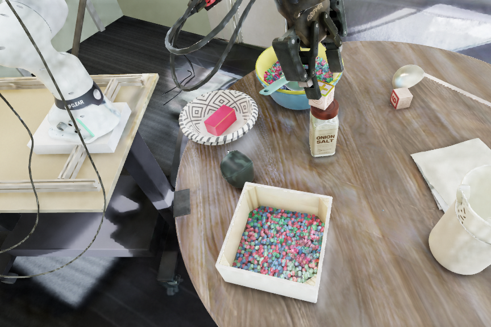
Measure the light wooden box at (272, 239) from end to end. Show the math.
Physical size ≈ 14.2 cm
Endpoints: (264, 290), (282, 188)
Size in the image = √((282 - 264)² + (290 - 188)²) = 104 px
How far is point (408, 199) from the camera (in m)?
0.499
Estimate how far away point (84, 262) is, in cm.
153.7
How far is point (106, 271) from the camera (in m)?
1.504
